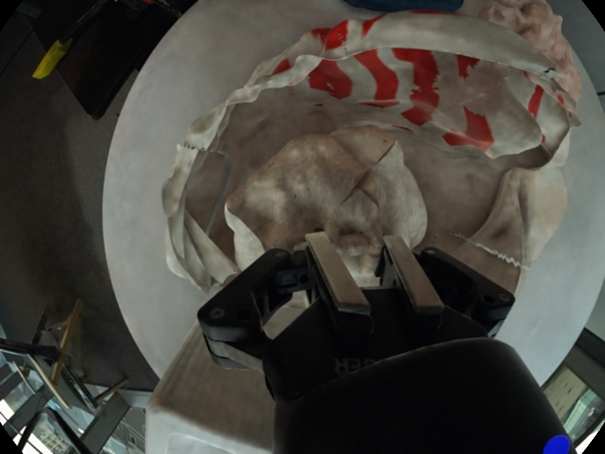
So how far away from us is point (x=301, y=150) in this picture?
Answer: about 14.9cm
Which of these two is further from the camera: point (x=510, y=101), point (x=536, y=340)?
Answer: point (x=536, y=340)
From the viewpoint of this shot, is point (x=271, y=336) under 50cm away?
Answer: yes
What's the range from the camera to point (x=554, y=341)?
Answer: about 28.9cm
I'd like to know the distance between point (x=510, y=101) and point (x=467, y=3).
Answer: about 27.9cm
